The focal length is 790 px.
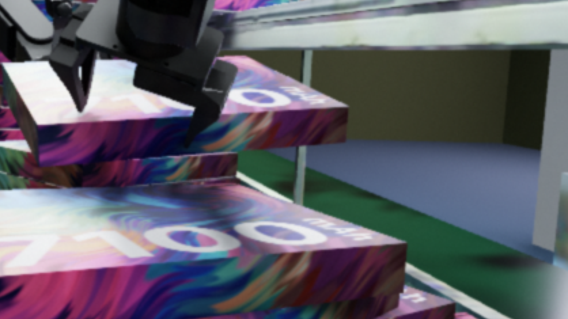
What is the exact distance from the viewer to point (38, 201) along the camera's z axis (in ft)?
1.990

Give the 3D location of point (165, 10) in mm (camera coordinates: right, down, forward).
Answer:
(-83, -105, 549)

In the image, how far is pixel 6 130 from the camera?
4.460 feet

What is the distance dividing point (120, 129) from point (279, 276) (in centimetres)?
23.5

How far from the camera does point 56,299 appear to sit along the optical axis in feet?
1.368

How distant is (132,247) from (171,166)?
25.21 inches

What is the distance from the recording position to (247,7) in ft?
4.153

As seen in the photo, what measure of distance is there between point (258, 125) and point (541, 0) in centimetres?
27.5

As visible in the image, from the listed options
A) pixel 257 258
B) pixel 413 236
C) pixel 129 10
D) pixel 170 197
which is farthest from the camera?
pixel 413 236

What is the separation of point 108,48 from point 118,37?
1.4cm

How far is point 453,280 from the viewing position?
156.0cm

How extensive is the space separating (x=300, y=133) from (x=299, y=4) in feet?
0.941

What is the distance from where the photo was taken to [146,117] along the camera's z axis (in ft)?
2.179

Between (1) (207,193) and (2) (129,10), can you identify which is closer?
(2) (129,10)

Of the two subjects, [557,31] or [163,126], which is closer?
[557,31]

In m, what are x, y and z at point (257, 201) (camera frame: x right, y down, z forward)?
(-0.022, 0.036, 0.664)

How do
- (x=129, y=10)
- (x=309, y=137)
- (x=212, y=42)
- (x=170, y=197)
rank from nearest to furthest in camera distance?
(x=129, y=10)
(x=212, y=42)
(x=170, y=197)
(x=309, y=137)

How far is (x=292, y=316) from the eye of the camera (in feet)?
1.643

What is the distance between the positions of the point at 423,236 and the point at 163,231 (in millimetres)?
1502

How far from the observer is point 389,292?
0.535 metres

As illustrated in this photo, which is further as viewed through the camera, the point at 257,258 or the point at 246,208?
the point at 246,208

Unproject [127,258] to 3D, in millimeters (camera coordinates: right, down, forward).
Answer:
(-90, 57, 450)

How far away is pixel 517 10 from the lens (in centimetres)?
55.6
